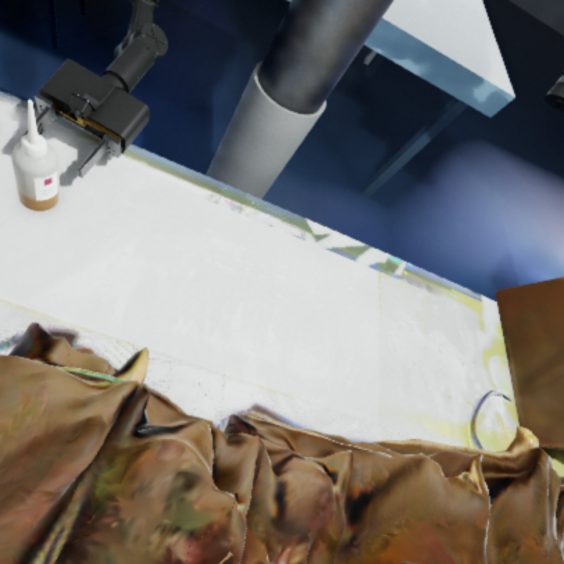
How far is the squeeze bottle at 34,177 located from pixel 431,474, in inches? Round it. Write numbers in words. Twenty-four inches.
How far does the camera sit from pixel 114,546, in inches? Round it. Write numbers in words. Twelve inches.
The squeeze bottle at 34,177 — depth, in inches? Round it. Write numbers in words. Eighteen inches.
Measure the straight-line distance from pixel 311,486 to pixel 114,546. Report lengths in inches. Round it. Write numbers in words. Eight inches.
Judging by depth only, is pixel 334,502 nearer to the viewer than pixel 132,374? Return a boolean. False
